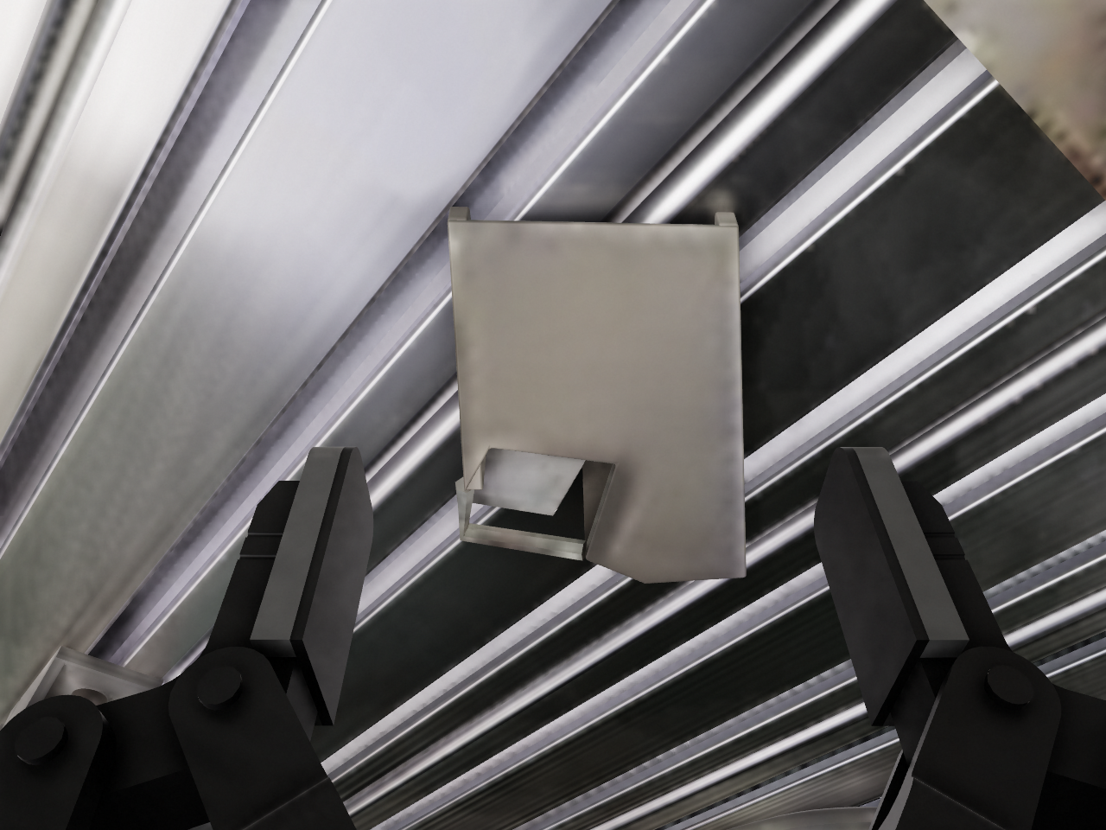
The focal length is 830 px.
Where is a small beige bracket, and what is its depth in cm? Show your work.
Position in the image: (560, 337)
Opposite edges: (593, 222), (600, 565)
Size in pixels = √((600 - 593)² + (565 - 222)²) = 343 px
Real size ≈ 5.8 cm
Depth = focal length · real size / size in pixels = 830 · 5.8 / 343 = 14.0 cm
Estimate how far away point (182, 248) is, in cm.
13.9
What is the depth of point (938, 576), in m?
0.11
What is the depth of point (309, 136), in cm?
12.6
